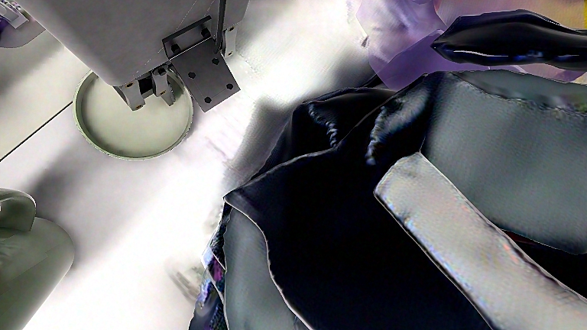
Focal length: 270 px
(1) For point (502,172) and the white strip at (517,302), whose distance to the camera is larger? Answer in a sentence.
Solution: In terms of distance to the camera, between point (502,172) and the white strip at (517,302) the larger belongs to point (502,172).
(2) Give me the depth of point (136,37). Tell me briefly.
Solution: Point (136,37) appears at a camera distance of 0.115 m.
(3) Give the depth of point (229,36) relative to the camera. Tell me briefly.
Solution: The depth of point (229,36) is 0.191 m.
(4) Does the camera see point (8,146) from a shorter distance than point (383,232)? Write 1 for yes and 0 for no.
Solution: 0
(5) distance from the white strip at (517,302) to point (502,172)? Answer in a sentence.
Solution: The segment joining the white strip at (517,302) and point (502,172) has a length of 0.078 m.
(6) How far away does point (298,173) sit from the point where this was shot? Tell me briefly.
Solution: In camera coordinates, point (298,173) has a depth of 0.171 m.
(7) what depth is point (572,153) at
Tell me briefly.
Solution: The depth of point (572,153) is 0.147 m.
